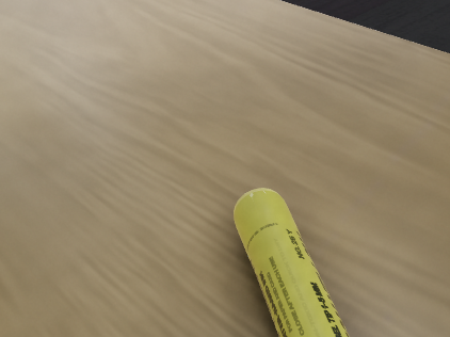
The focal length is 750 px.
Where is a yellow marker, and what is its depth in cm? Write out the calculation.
Position in the image: (285, 263)
Edges: (273, 320), (329, 295)
Size in pixels = √((329 - 273)² + (320 - 295)²) = 61 px
Physical size ≈ 1.7 cm
Distance = focal length × physical size / size in pixels = 750 × 1.7 / 61 = 20.9 cm
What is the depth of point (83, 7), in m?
0.470
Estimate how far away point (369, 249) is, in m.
0.237
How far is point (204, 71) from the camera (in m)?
0.365
